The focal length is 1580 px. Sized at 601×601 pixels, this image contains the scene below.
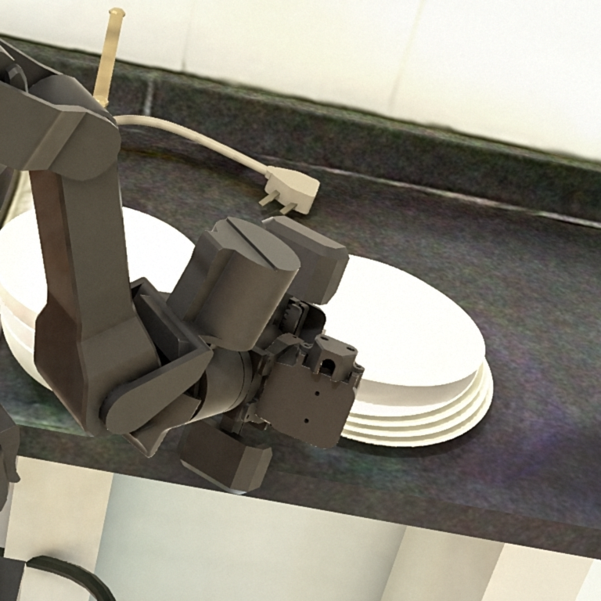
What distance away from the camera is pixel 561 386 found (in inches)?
51.05

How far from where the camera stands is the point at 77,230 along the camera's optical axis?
32.35 inches

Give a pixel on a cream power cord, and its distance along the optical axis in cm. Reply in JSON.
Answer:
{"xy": [299, 191], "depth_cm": 139.2}

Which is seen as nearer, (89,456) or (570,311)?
(89,456)

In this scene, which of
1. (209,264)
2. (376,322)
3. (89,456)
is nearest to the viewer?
(209,264)

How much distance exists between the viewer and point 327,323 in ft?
3.96

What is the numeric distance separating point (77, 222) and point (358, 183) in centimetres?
69.1

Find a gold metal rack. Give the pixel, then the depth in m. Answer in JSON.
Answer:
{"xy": [112, 37], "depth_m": 1.232}

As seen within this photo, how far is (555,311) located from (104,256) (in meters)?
0.63

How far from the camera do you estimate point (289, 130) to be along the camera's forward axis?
4.842 ft

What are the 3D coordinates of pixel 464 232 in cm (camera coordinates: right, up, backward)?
(15.1, 6.2, -145.5)

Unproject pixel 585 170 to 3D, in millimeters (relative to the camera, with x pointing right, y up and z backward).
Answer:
(270, 123, -1492)

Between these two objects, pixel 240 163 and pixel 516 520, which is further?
pixel 240 163

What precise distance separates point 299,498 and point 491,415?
185mm

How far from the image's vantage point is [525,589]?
4.549 ft

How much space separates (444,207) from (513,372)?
240 mm

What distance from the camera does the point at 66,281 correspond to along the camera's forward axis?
85.1cm

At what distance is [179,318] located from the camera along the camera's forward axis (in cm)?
93.6

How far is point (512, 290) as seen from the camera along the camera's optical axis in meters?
1.40
